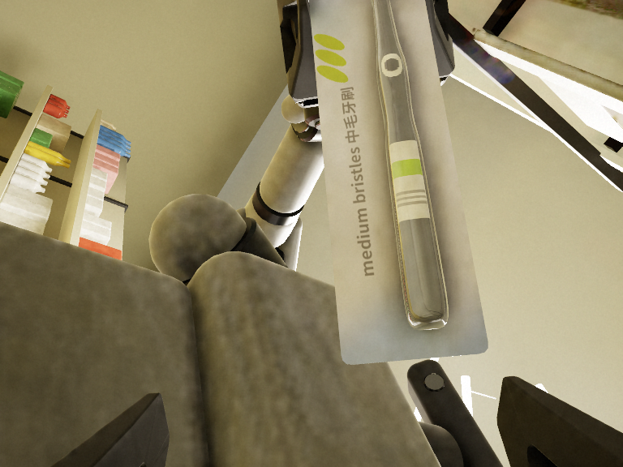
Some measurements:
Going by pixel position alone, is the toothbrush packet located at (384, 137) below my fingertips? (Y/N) N
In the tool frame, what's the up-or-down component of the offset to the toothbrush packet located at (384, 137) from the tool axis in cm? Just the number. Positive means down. -3.7
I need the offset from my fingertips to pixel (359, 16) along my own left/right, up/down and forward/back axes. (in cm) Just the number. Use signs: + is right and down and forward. +2.2, -8.6, +16.6
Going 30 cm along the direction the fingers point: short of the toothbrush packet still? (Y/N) N
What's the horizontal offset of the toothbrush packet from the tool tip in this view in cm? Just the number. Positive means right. +3.0
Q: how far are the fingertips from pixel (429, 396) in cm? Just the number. 32.9
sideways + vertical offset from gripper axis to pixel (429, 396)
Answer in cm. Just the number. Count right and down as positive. +10.2, +20.9
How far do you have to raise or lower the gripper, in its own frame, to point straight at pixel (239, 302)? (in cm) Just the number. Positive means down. +5.9
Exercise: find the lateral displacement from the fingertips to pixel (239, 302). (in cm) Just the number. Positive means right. -4.1
